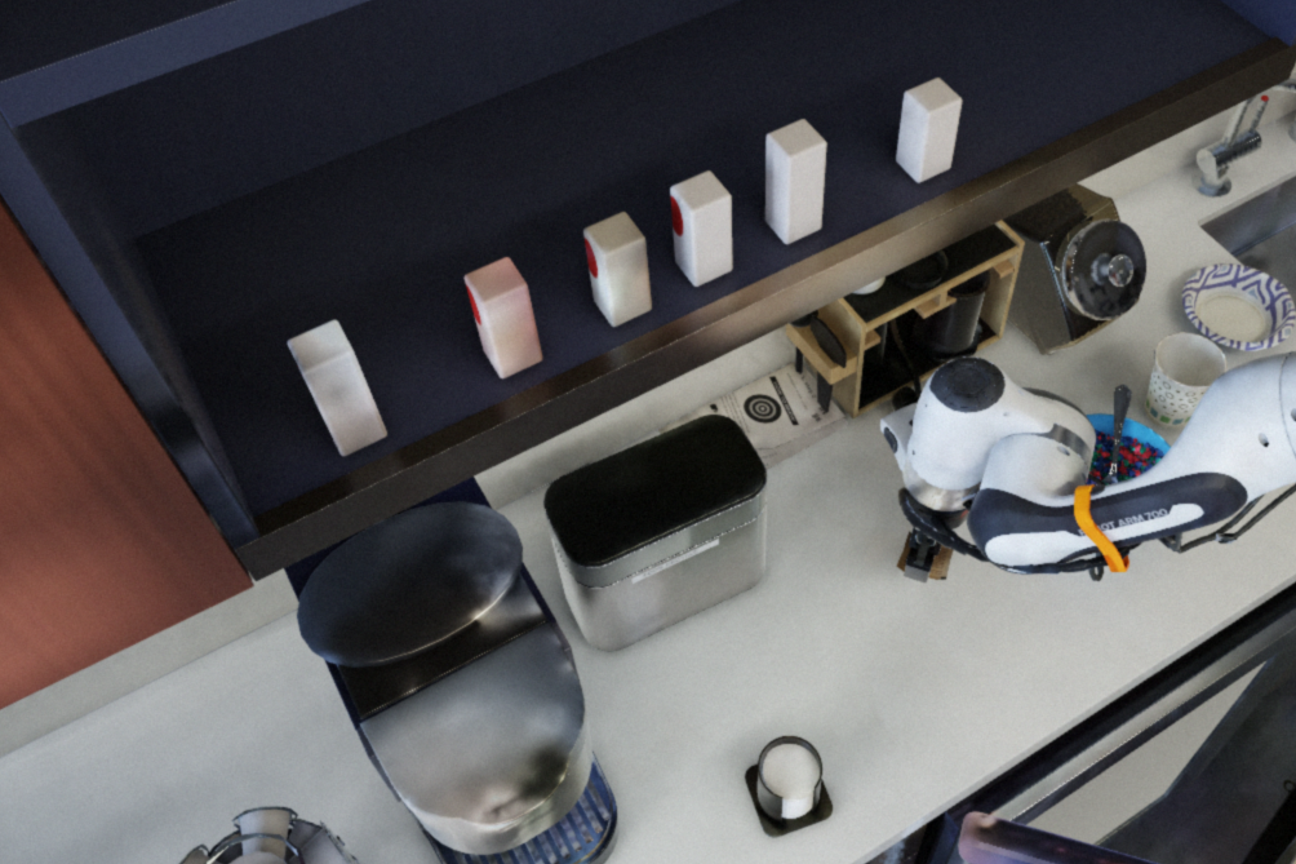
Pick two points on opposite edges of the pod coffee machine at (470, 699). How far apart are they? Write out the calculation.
Physical span ≈ 19.5 cm
Opposite edges: (365, 751), (571, 651)
Span in the image = sqrt((571 - 365)^2 + (751 - 651)^2) = 229 px
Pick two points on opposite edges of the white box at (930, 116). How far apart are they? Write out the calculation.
Physical span ≈ 8.8 cm
Opposite edges: (922, 181), (935, 77)
Span in the image = sqrt((935 - 922)^2 + (181 - 77)^2) = 105 px
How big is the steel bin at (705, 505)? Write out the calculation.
Physical span ≈ 24.9 cm
Opposite edges: (560, 575), (766, 488)
Span in the image = sqrt((766 - 560)^2 + (575 - 488)^2) = 224 px
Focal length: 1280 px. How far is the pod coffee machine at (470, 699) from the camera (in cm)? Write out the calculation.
Depth = focal length * physical span / span in the image = 1280 * 19.5 / 229 = 109.0 cm
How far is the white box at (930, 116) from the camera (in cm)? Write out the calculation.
Depth = focal length * physical span / span in the image = 1280 * 8.8 / 105 = 107.3 cm
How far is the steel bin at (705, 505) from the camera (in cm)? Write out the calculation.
Depth = focal length * physical span / span in the image = 1280 * 24.9 / 224 = 142.3 cm
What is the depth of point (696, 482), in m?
1.392
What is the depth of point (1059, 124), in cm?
112.3
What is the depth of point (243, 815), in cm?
117.7
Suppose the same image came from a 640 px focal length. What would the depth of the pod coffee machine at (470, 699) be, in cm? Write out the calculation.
Depth = focal length * physical span / span in the image = 640 * 19.5 / 229 = 54.5 cm
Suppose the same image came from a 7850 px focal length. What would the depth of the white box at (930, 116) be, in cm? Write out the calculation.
Depth = focal length * physical span / span in the image = 7850 * 8.8 / 105 = 657.9 cm
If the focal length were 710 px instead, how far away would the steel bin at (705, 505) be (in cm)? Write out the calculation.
Depth = focal length * physical span / span in the image = 710 * 24.9 / 224 = 78.9 cm
